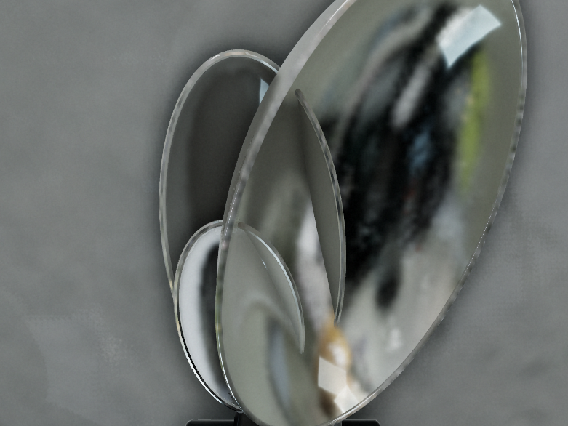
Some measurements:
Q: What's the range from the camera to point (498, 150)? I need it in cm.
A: 7.3 cm
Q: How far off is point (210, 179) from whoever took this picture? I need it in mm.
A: 79 mm
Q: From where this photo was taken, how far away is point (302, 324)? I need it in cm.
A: 8.2 cm
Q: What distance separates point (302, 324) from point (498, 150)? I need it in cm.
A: 2.7 cm
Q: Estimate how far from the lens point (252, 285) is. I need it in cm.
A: 7.9 cm
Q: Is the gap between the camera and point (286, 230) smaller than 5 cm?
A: nope
